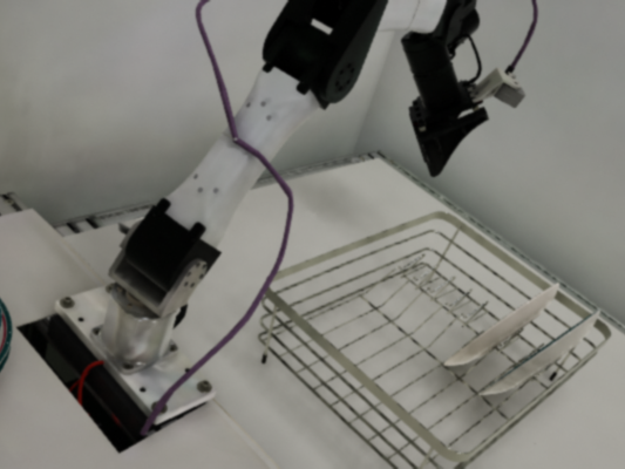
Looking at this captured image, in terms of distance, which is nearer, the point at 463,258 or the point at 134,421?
the point at 134,421

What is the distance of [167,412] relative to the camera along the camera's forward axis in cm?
82.0

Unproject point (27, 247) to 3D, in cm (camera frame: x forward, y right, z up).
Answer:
(100.8, -36.3, -1.7)

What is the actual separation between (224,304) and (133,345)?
0.213 meters

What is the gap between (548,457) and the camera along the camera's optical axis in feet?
3.216

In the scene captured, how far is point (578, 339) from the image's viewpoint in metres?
0.928

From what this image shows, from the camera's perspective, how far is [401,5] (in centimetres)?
89.8

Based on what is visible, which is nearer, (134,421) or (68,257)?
(134,421)

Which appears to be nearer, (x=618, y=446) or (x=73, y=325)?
(x=73, y=325)

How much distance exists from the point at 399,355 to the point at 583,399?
10.93 inches

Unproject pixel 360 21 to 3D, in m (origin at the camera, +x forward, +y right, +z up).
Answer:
(0.806, 0.049, 0.219)

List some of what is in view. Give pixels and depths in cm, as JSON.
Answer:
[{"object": "silver wire dish rack", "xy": [421, 432], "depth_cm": 79.2}, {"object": "white plate", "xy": [564, 339], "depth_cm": 90.2}]

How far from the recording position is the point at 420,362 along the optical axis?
41.65 inches

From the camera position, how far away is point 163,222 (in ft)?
2.673

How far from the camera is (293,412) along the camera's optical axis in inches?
35.97

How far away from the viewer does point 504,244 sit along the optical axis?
56.45 inches

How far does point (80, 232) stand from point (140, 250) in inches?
11.23

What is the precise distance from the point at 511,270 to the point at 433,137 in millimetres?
348
